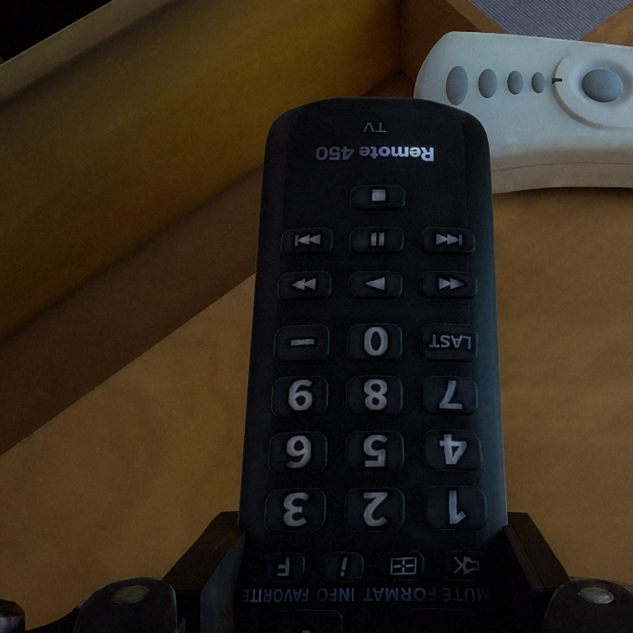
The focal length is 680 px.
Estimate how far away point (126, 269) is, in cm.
49.3
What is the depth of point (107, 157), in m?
0.41
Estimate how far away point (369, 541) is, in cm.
12.2
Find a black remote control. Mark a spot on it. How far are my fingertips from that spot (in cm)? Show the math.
Where the fingertips would meet: at (374, 558), depth ≈ 13.8 cm
Black remote control: at (400, 244), depth ≈ 13.9 cm
Ahead = object depth - fingertip depth = 13.9 - 13.8 = 0.1 cm
Right of the fingertips ≈ 0.5 cm
Down from the fingertips ≈ -6.4 cm
Total distance = √(ahead² + right² + down²) = √(0.1² + 0.5² + (-6.4)²) = 6.4 cm
